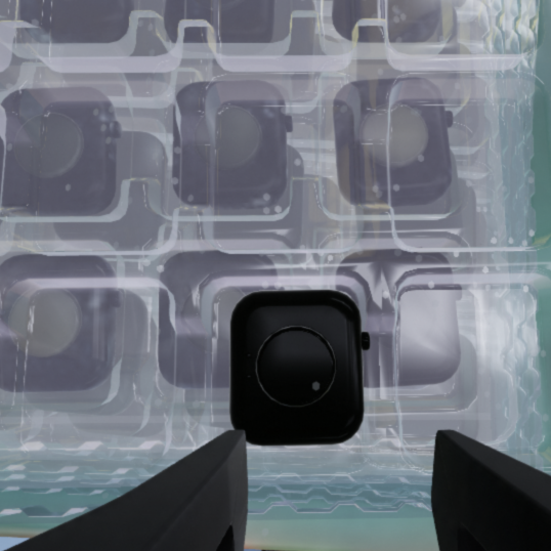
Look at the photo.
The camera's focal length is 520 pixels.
Need depth of the black watch case at 291,355 from the camera. I need it in centimetres. Leave out the unit.
14.6
Need depth of the spot at pixel 409,528 from the camera. I need it in centimetres. Leave out the unit.
22.0
Need depth of the spot at pixel 339,386 from the camera. I need it in centimetres. Leave out the unit.
14.5
Need depth of the spot at pixel 469,544 from the camera. I need it in centimetres. Leave out the unit.
6.8
